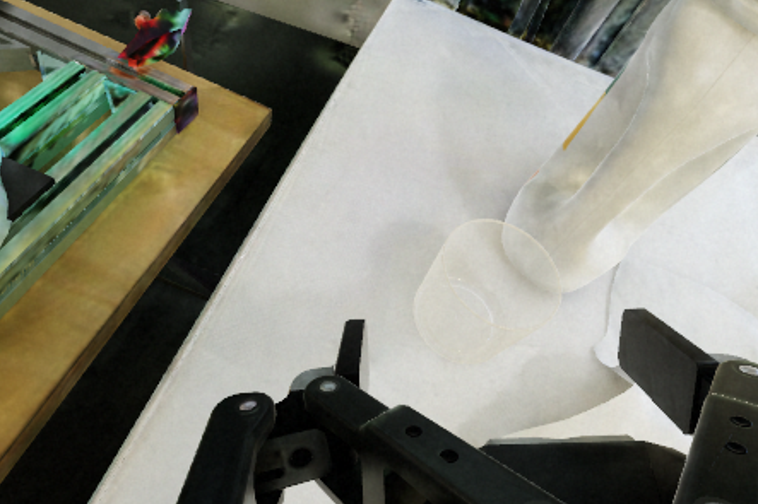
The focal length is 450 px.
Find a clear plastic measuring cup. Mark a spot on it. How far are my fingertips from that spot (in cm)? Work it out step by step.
Where the fingertips would meet: pixel (484, 323), depth ≈ 16.7 cm
Clear plastic measuring cup: pixel (512, 299), depth ≈ 27.2 cm
Forward = object depth − fingertip depth = 27.2 − 16.7 = 10.5 cm
Right of the fingertips ≈ 4.3 cm
Down from the fingertips ≈ 0.4 cm
Straight-line distance = √(forward² + right² + down²) = √(10.5² + 4.3² + 0.4²) = 11.4 cm
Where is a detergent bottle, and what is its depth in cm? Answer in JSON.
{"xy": [693, 108], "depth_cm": 20.1}
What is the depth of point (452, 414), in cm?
24.2
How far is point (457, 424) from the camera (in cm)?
24.0
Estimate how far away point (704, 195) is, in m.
0.405
